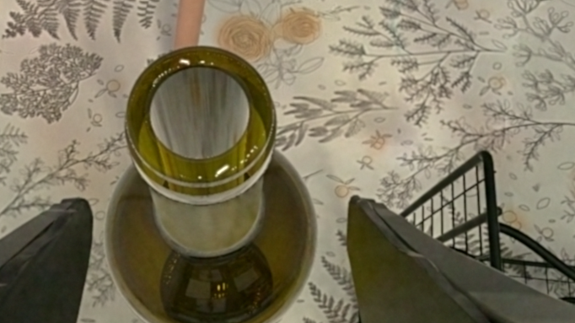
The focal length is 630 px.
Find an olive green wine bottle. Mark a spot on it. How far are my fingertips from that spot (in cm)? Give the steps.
Where the fingertips would meet: pixel (220, 191), depth ≈ 14.1 cm
Olive green wine bottle: pixel (217, 228), depth ≈ 14.8 cm
Ahead = object depth − fingertip depth = 14.8 − 14.1 = 0.7 cm
Right of the fingertips ≈ -0.1 cm
Down from the fingertips ≈ 1.0 cm
Total distance = √(ahead² + right² + down²) = √(0.7² + (-0.1)² + 1.0²) = 1.2 cm
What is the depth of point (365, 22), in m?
0.454
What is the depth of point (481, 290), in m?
0.088
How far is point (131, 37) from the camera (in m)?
0.451
